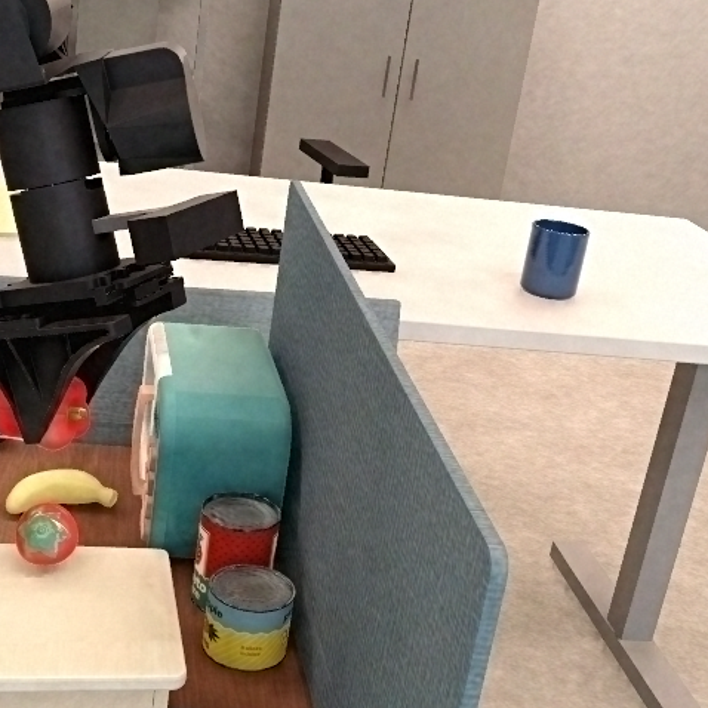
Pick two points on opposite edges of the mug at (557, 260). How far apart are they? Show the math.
Actual size: about 7.8 cm
Edges: (526, 253), (582, 266)
Size in the image = sqrt((582 - 526)^2 + (266 - 253)^2) = 57 px
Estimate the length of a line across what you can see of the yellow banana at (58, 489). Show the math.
Actual size: about 8.3 cm
Edges: (9, 493), (103, 486)
Size in the image = sqrt((103 - 9)^2 + (493 - 486)^2) = 94 px
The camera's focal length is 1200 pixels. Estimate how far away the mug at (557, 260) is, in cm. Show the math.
Depth = focal length * actual size / size in the image = 1200 * 7.8 / 57 = 164.2 cm
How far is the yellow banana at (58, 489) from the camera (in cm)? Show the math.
Depth = focal length * actual size / size in the image = 1200 * 8.3 / 94 = 106.0 cm
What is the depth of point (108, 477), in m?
1.132
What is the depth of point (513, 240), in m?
1.957
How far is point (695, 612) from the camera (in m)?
2.358
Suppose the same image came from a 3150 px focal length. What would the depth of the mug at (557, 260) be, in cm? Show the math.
Depth = focal length * actual size / size in the image = 3150 * 7.8 / 57 = 431.1 cm
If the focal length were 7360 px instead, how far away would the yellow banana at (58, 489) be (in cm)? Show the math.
Depth = focal length * actual size / size in the image = 7360 * 8.3 / 94 = 649.9 cm
